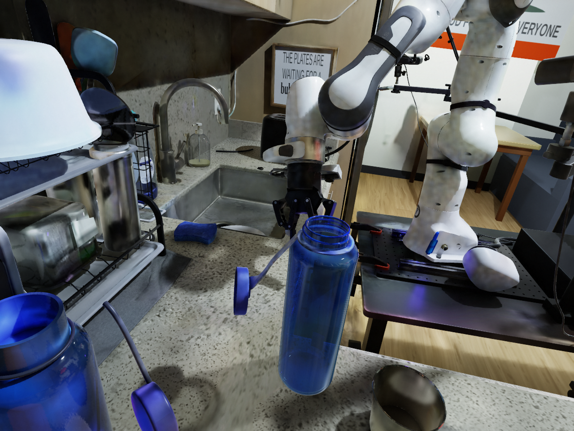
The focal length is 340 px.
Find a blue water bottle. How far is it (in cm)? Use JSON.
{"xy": [312, 349], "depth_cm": 47.9}
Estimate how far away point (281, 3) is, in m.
1.37
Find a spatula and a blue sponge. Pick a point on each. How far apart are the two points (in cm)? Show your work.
Spatula: pixel (88, 41), depth: about 63.0 cm
Blue sponge: pixel (186, 231), depth: about 89.8 cm
Difference in the image plane: about 37.7 cm
Depth difference = 89.8 - 63.0 = 26.8 cm
Distance = sqrt(difference in the image plane^2 + depth difference^2) = sqrt(37.7^2 + 26.8^2) = 46.3 cm
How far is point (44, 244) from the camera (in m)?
0.57
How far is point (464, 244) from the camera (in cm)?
97.4
